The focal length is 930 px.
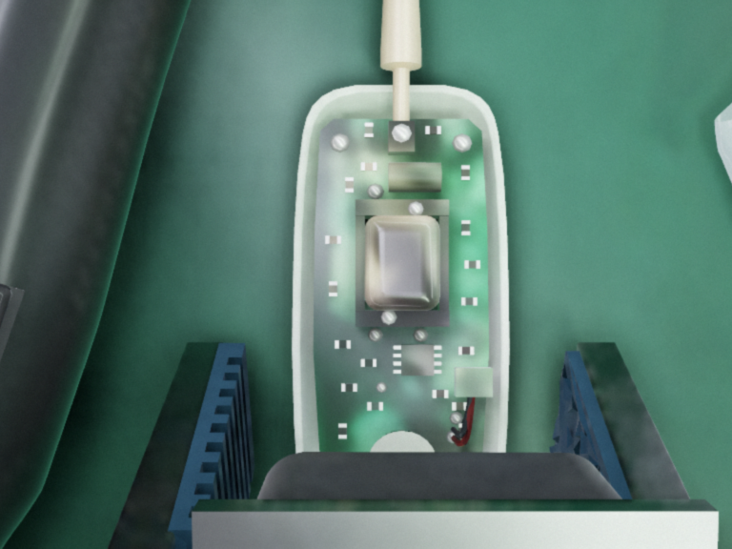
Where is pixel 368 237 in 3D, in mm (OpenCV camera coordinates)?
(0, -6, 144)

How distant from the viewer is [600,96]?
0.162 metres

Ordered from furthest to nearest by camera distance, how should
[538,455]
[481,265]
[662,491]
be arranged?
[481,265] → [662,491] → [538,455]

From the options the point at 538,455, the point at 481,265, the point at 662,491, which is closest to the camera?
the point at 538,455

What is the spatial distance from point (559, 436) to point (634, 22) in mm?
74

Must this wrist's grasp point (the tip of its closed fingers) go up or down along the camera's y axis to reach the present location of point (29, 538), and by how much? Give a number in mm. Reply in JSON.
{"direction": "down", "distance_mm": 24}

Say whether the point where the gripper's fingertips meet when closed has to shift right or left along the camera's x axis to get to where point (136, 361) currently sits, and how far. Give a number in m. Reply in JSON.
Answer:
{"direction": "left", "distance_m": 0.045}

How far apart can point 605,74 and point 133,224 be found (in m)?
0.086

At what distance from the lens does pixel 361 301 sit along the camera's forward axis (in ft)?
0.481

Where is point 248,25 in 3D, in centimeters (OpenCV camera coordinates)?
(-2.1, -4.4, 16.3)

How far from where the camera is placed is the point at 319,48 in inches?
6.40

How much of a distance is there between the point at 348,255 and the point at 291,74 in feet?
0.115

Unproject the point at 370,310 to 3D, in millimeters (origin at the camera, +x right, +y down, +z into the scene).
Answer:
(1, 6, 152)

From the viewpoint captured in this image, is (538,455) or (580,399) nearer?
(538,455)

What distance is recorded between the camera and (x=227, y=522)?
4.8cm

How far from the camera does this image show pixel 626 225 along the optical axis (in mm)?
161

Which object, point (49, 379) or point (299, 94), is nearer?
point (49, 379)

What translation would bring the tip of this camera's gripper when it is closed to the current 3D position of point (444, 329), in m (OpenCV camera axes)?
(0.007, -0.012, 0.004)

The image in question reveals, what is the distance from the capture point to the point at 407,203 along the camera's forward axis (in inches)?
5.75

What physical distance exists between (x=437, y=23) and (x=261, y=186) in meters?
0.042

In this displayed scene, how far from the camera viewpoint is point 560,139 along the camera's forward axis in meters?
0.162

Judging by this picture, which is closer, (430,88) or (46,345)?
(46,345)

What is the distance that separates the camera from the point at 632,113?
6.37 inches

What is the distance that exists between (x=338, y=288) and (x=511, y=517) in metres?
0.105

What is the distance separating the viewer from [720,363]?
160mm

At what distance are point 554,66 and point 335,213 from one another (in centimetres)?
4.7

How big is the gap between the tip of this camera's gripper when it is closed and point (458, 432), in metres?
0.010
